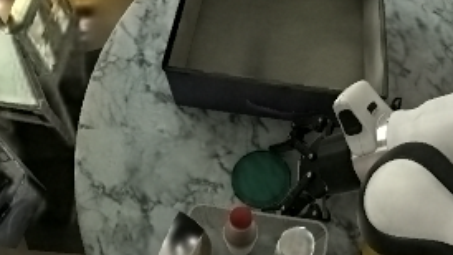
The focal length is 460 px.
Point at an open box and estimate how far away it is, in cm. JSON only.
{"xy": [293, 55], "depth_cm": 73.3}
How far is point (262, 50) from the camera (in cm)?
74.4
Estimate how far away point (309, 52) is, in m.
0.73
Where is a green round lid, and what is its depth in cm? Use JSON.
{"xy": [273, 173], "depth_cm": 64.2}
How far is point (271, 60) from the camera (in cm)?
73.3
